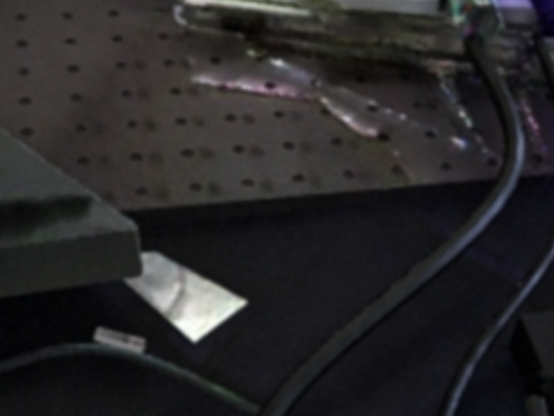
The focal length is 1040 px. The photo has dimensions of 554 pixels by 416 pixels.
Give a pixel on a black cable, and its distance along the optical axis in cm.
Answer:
(496, 94), 50.3 cm

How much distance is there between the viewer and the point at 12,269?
430 mm

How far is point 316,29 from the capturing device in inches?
22.84

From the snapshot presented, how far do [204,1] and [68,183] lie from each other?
17.7 cm

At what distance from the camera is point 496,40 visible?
574mm

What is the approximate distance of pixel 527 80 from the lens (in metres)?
0.58

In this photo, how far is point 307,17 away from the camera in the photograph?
578 millimetres

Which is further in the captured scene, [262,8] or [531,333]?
[262,8]

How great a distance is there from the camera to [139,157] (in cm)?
52.7

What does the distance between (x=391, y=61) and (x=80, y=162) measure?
18.5 centimetres

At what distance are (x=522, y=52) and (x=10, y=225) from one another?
11.71 inches

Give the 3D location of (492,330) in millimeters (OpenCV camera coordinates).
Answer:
(92, 53, 443)

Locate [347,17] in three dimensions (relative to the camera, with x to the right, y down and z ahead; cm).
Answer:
(3.9, -10.5, 58.0)

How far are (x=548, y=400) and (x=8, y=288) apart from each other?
0.754ft

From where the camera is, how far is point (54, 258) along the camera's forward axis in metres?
0.43

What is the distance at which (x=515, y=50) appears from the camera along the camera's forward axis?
573 millimetres
